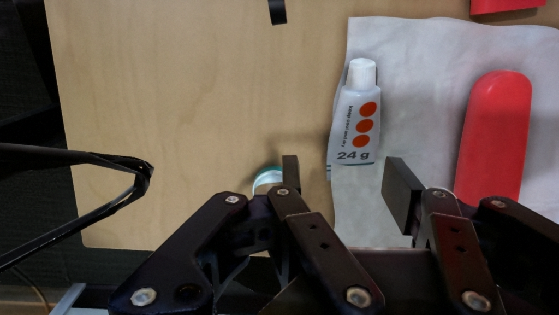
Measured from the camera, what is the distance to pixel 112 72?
22.6 cm

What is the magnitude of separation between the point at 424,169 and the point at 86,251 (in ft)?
4.162

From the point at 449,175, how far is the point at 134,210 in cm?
24.6

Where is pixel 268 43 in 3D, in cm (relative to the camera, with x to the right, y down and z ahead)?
(-0.7, -7.5, 22.1)

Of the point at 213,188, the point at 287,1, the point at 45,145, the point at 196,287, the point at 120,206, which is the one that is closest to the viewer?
the point at 196,287

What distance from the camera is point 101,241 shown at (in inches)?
10.77

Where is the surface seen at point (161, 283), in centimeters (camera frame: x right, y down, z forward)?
(-2.9, 3.0, 8.1)

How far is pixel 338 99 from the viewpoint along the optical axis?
23.1 cm

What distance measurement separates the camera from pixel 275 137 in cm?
24.4

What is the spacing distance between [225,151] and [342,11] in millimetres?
124

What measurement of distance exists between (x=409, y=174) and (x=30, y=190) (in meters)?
1.298

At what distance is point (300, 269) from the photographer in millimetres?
105

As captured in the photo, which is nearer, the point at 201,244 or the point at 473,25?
the point at 201,244

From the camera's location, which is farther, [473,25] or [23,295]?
[23,295]

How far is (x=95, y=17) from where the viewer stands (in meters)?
0.214

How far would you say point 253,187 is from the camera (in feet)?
0.797

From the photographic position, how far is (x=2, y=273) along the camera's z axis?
1.216 metres
